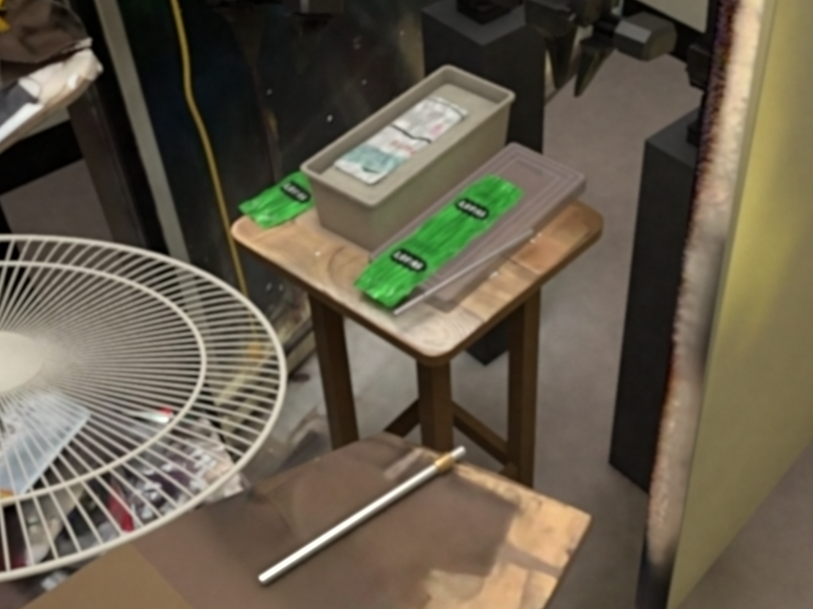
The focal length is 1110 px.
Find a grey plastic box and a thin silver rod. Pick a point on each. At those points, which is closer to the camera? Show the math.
Grey plastic box: at (421, 181), depth ≈ 130.9 cm
Thin silver rod: at (267, 575), depth ≈ 82.9 cm
Depths: 82.9 < 130.9
Closer to the camera: thin silver rod
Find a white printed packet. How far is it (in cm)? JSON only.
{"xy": [419, 124], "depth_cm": 137.4}
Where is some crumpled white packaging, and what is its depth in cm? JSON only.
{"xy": [61, 80], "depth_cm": 123.5}
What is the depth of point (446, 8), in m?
1.730
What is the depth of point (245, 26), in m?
1.362
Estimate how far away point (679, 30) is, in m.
2.925
